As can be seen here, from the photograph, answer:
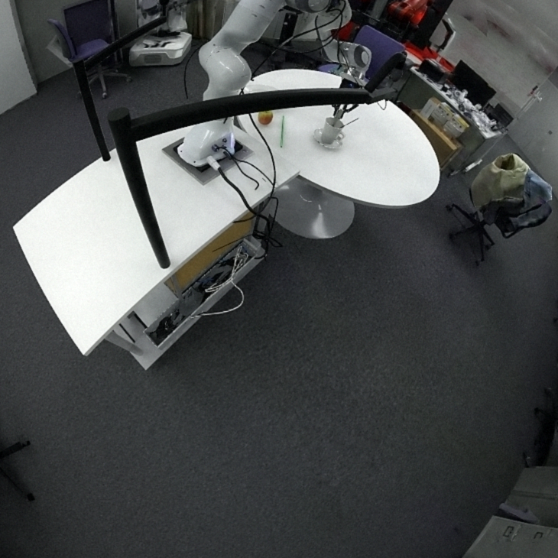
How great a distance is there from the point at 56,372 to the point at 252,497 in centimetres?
129.5

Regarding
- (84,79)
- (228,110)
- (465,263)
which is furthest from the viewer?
(465,263)

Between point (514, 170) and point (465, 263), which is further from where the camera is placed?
point (465, 263)

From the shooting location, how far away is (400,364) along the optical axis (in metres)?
1.60

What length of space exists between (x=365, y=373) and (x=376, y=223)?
1122 mm

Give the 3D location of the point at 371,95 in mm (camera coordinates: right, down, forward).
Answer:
(207, -408, 495)

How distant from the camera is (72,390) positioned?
1.13 m

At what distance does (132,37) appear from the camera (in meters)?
0.61

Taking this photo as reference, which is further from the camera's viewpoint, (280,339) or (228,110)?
(280,339)

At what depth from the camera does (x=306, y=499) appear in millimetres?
1176

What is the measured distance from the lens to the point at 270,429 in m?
1.31

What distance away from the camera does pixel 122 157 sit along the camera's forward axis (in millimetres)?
352

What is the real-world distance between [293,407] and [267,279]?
0.75m

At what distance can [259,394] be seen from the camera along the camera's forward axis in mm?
1371

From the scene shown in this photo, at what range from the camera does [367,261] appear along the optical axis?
1.84m

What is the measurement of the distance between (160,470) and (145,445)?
15.8 cm

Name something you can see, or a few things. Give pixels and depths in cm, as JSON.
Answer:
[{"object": "black office chair", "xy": [479, 227], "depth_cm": 208.4}, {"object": "beige jacket", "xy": [491, 181], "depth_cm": 154.8}, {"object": "white mug", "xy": [331, 134], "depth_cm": 107.6}]

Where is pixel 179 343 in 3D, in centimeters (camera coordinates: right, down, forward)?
(-53.5, 34.6, 138.2)
